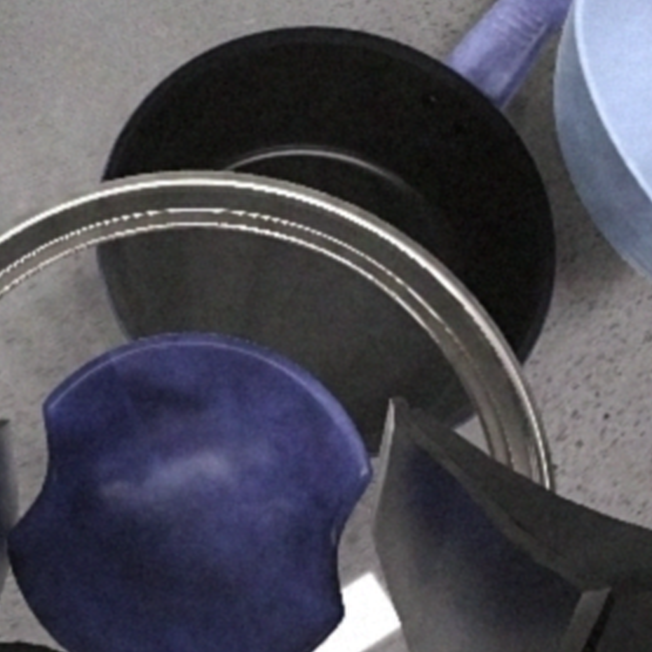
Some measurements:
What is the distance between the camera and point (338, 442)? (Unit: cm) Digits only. 11.8
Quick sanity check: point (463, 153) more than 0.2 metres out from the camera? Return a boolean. true
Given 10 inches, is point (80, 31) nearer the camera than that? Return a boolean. false
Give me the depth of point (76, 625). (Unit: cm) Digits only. 10.4
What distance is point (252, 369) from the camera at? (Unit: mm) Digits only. 120
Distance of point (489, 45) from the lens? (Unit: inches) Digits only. 11.4
